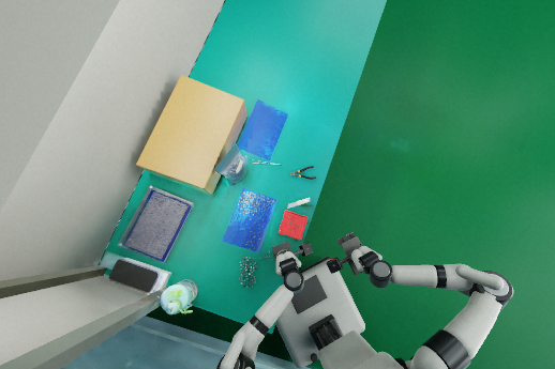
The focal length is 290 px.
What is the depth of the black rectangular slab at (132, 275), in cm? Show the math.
Actual size ≈ 15.7 cm
Edge pixels: (112, 268), (155, 283)
Size in pixels = sqrt((155 - 112)^2 + (283 - 268)^2) = 46 px
Depth = focal length * actual size / size in pixels = 290 * 15.7 / 46 = 99.0 cm
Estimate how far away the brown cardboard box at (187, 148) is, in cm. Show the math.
Actual size ≈ 38.3 cm
Edge pixels: (173, 181), (215, 87)
Size in pixels = sqrt((215 - 173)^2 + (181 - 87)^2) = 103 px
Depth = focal length * actual size / size in pixels = 290 * 38.3 / 103 = 107.8 cm
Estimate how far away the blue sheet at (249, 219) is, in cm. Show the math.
Actual size ≈ 15.0 cm
Edge pixels: (232, 214), (267, 226)
Size in pixels = sqrt((267 - 232)^2 + (226 - 214)^2) = 37 px
Depth = focal length * actual size / size in pixels = 290 * 15.0 / 37 = 117.6 cm
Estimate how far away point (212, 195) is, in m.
1.158
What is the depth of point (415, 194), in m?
2.085
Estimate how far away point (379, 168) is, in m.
2.079
